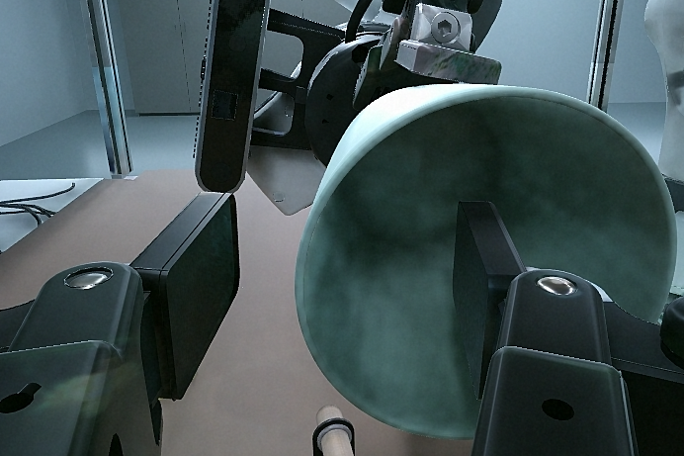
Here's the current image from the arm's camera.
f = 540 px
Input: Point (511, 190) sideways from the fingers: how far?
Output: right: 4.8 cm
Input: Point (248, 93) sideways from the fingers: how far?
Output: left: 6.0 cm
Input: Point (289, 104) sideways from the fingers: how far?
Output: left: 4.7 cm
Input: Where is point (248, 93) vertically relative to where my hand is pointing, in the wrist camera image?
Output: up: 1.0 cm
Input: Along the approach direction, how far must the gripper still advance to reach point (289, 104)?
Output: 21.1 cm
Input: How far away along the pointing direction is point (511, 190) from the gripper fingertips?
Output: 5.8 cm
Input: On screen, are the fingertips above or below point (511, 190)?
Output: below
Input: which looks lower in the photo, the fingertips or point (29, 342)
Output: point (29, 342)
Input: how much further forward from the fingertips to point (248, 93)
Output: 16.6 cm
